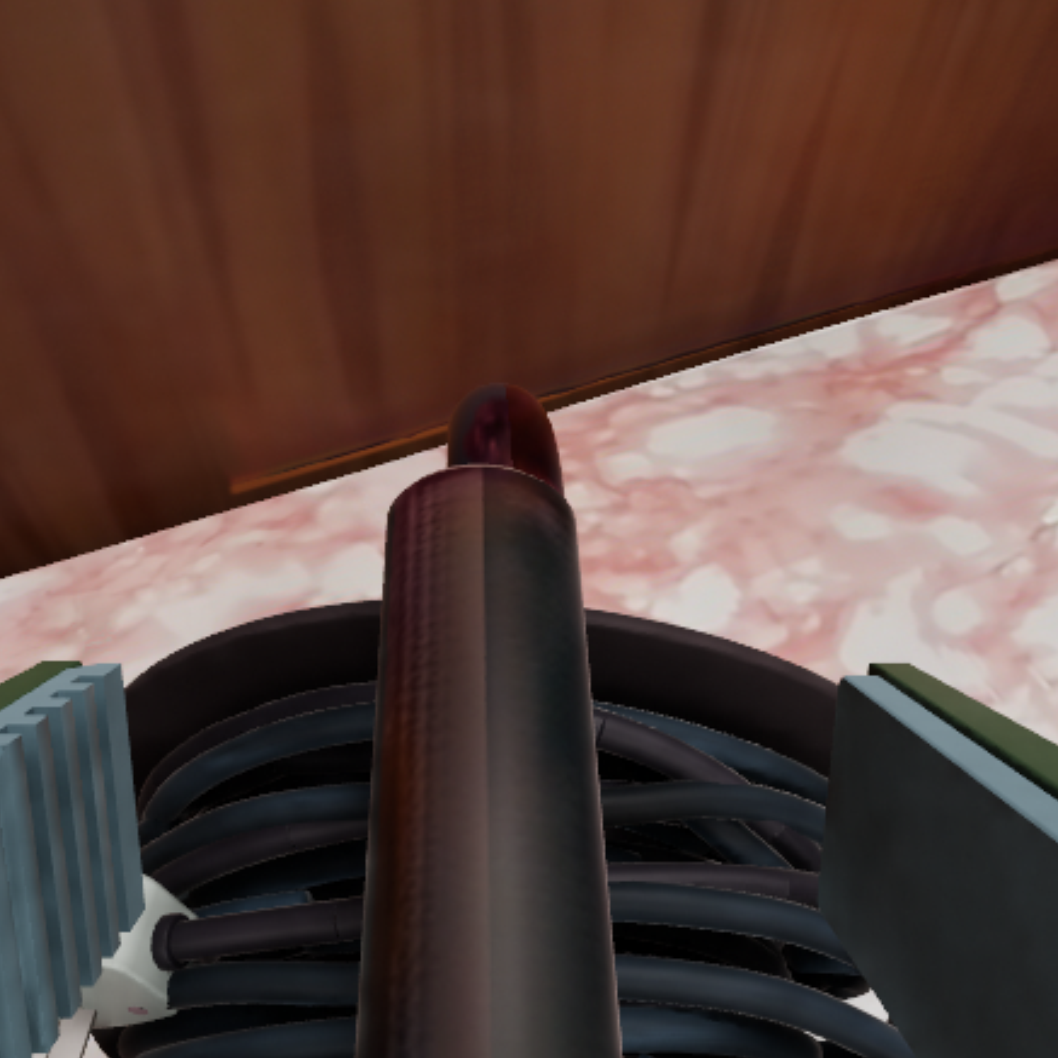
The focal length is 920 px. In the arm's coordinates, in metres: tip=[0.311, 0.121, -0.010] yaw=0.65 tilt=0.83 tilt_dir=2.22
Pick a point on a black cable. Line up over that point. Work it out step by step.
Black cable: at (182, 933)
Spot straight below the gripper: (474, 862)
Offset right in the picture ~ -0.054 m
Offset up in the picture ~ 0.013 m (as if seen from straight overhead; perspective puts the point's pixel below the landing spot)
Picture right, in the arm's axes = (cos(yaw), sin(yaw)) = (cos(0.65), sin(0.65)) = (0.796, 0.605)
Picture up, in the arm's axes = (-sin(yaw), cos(yaw)) = (-0.605, 0.796)
Move = offset right * picture right + offset up * picture up = -0.054 * (0.796, 0.605) + 0.013 * (-0.605, 0.796) = (-0.051, -0.022) m
Goal = tip + move = (0.311, 0.121) + (-0.051, -0.022) = (0.260, 0.099) m
Length of the move = sqrt((-0.051)**2 + (-0.022)**2) = 0.056 m
Already lined up (within 0.02 m)? 0.056 >= 0.02, so no
